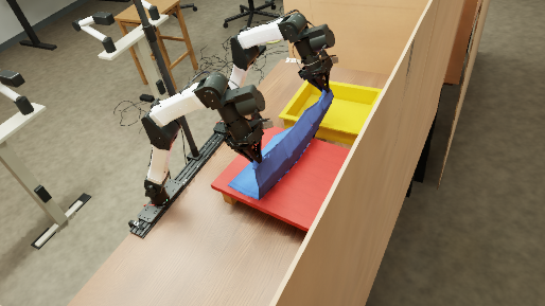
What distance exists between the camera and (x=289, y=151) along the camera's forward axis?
1.25 metres

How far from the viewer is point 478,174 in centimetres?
228.7

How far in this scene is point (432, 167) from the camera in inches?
93.13

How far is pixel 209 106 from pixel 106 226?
5.631 ft

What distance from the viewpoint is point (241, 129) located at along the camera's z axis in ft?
3.41

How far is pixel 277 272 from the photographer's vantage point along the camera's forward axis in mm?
1184

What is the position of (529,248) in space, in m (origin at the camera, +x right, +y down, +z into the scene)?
(1.232, 0.458, 1.926)

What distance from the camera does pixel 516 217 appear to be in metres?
2.05

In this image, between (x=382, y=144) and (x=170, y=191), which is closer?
(x=382, y=144)

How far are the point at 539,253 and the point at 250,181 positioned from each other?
1.50m

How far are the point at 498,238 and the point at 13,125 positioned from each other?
2.56 metres

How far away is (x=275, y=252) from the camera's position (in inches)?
48.64

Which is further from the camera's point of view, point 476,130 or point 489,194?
point 476,130

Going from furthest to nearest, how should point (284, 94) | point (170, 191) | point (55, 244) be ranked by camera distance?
1. point (55, 244)
2. point (284, 94)
3. point (170, 191)

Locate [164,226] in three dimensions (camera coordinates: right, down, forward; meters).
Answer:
(-0.387, 0.263, 1.369)

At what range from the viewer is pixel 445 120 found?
8.689ft

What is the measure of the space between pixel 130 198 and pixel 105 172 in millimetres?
386
